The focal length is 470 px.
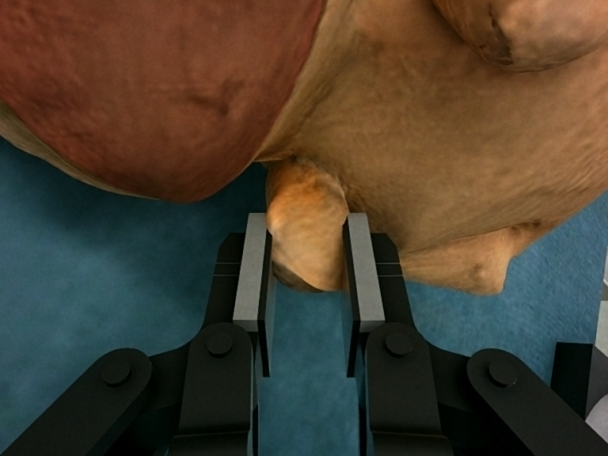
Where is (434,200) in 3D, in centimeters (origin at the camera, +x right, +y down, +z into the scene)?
(3.3, -0.7, 12.0)

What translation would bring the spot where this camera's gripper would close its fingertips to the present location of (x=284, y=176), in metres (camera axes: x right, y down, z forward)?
(-0.007, -0.022, 0.008)

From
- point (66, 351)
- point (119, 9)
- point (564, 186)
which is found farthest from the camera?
point (66, 351)

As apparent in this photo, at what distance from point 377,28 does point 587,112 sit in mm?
48

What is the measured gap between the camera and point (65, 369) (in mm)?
146

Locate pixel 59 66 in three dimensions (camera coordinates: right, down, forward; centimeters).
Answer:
(-3.9, -2.6, 7.5)

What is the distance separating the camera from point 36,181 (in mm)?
149

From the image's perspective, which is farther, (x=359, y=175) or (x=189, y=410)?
(x=359, y=175)

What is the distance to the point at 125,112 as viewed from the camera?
3.08 inches

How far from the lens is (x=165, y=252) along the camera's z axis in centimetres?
17.0

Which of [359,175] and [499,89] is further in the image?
[359,175]

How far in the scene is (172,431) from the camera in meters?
0.093

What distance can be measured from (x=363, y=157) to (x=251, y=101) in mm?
42

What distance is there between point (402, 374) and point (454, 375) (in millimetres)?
13

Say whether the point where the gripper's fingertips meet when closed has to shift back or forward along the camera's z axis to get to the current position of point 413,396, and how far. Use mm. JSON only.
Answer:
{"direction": "back", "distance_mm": 43}

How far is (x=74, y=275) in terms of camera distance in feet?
0.496

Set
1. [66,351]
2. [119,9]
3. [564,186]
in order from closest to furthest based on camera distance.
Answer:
[119,9] → [564,186] → [66,351]

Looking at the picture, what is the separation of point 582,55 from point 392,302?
0.059 metres

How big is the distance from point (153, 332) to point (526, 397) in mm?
122

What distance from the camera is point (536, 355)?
1.000 ft

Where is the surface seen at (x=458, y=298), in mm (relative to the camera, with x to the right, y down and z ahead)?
(87, 40, 266)

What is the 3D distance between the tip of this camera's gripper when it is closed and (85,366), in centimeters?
8.3

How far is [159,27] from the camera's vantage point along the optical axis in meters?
0.072

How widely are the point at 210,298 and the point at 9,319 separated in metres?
0.075

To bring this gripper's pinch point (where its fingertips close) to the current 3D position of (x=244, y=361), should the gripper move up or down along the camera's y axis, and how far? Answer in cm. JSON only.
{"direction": "down", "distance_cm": 1.8}

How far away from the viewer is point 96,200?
0.159m

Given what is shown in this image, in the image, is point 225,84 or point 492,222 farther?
point 492,222
